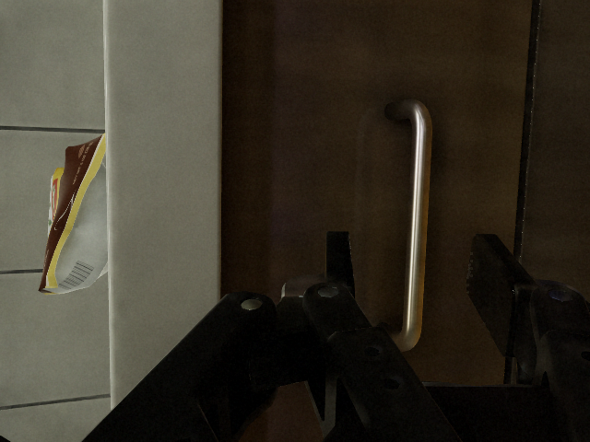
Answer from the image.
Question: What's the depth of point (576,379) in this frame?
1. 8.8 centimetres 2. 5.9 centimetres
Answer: 1.

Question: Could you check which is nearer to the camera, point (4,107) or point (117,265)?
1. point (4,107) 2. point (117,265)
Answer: 2.

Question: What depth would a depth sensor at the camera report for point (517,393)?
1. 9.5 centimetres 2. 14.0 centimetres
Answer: 1.

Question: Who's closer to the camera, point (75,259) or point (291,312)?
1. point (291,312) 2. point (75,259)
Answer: 1.

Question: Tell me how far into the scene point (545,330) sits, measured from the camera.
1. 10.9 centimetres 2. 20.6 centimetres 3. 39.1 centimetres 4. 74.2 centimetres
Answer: 1.

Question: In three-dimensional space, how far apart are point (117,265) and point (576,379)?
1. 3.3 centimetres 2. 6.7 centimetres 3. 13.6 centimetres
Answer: 3.

